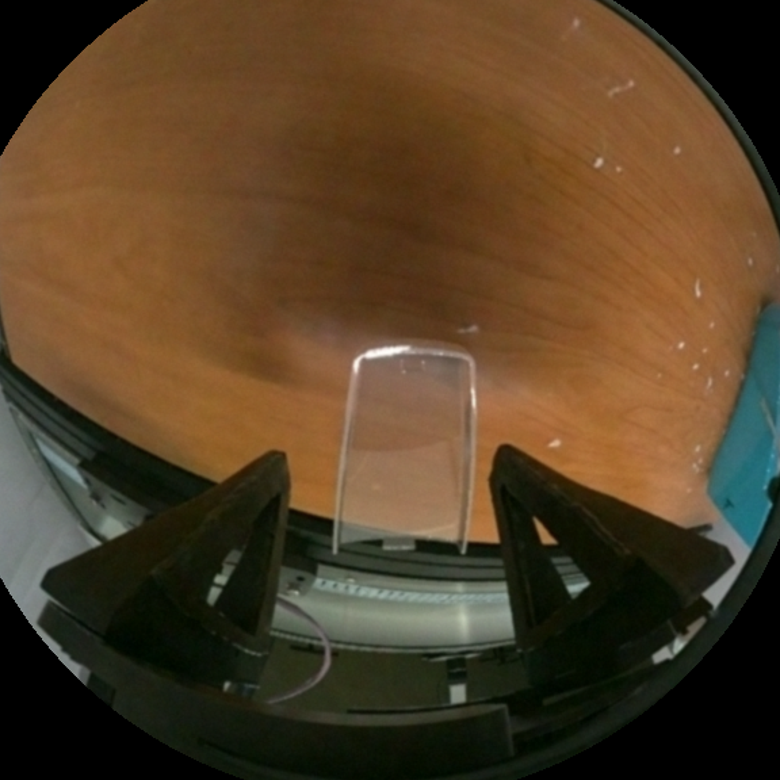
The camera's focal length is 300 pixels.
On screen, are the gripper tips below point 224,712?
No.
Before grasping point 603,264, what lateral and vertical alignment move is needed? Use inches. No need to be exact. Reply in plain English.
Move the gripper 3 in to the right and 3 in up.
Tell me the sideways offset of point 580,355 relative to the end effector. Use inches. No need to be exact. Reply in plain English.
Roughly 3 in to the right for point 580,355.
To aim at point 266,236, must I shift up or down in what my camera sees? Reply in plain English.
Up in the wrist-cam view.
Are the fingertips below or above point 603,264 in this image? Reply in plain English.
In the image, the fingertips are below point 603,264.
